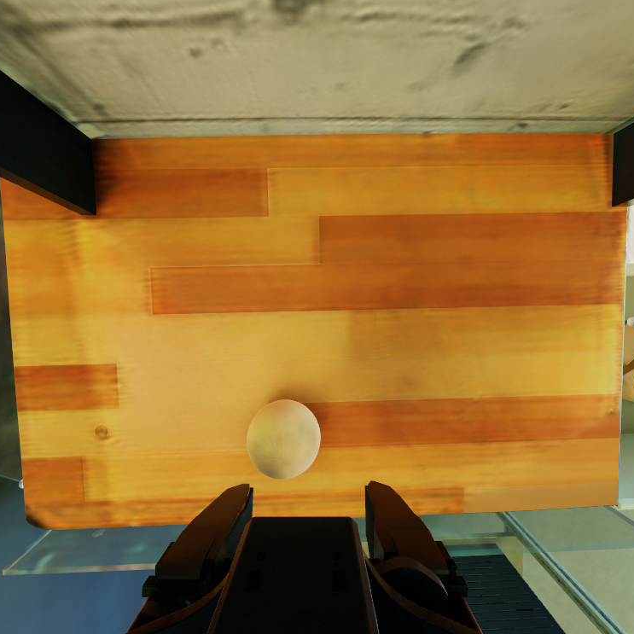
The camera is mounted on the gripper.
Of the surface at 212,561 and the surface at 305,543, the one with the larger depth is the surface at 212,561.
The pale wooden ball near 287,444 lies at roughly 5.4 inches from the camera.
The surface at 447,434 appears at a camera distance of 7.1 inches.
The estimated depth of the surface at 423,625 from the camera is 2.5 inches.
